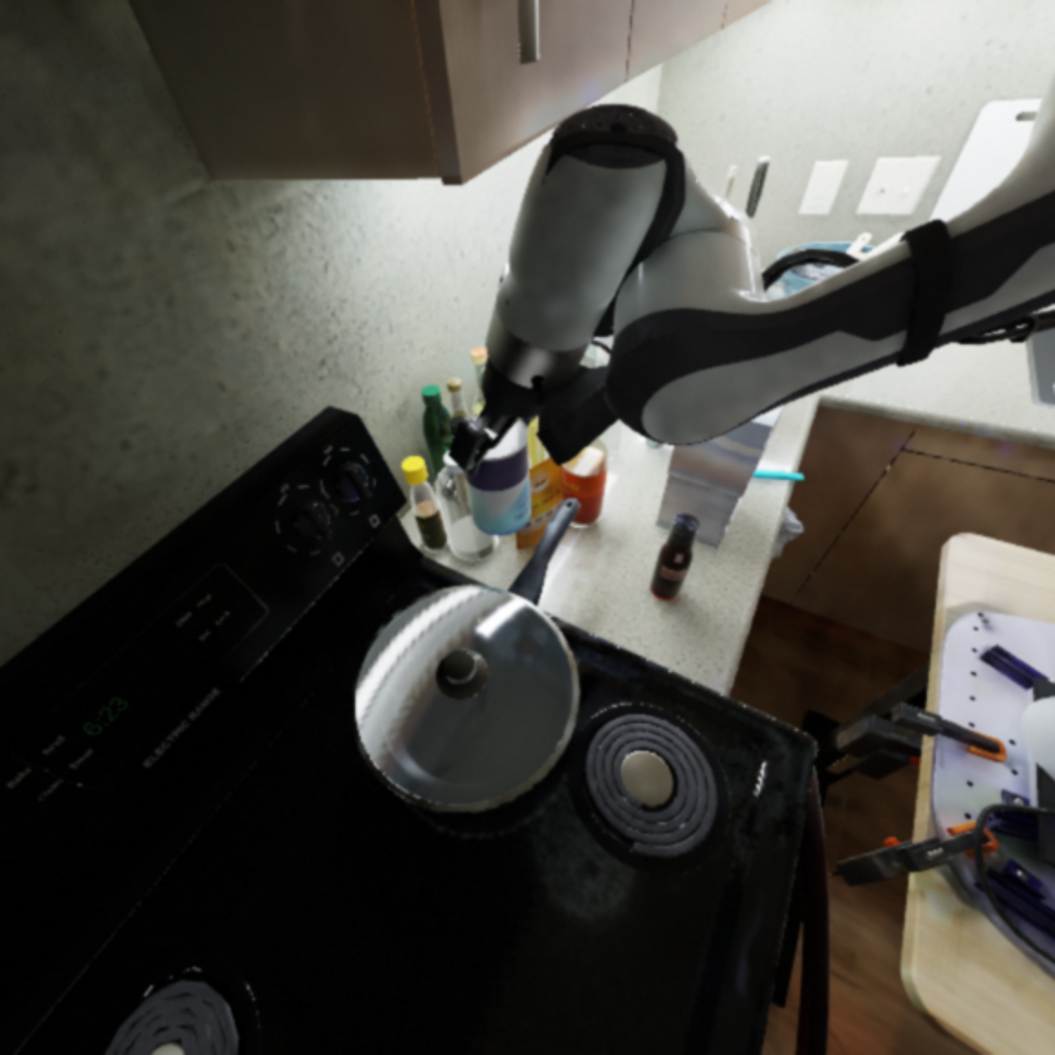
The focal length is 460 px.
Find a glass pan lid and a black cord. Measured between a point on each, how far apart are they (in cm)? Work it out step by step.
Glass pan lid: at (455, 742), depth ≈ 50.0 cm
Black cord: at (980, 867), depth ≈ 49.9 cm
Offset in the image plane ≈ 58.2 cm
Depth offset = 50.0 - 49.9 = 0.1 cm
Total distance = √(offset in the image plane² + depth offset²) = √(58.2² + 0.1²) = 58.2 cm
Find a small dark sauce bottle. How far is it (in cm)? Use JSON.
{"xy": [669, 561], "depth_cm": 65.9}
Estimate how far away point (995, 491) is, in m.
0.973
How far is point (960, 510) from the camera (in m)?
1.033
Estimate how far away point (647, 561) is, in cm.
78.1
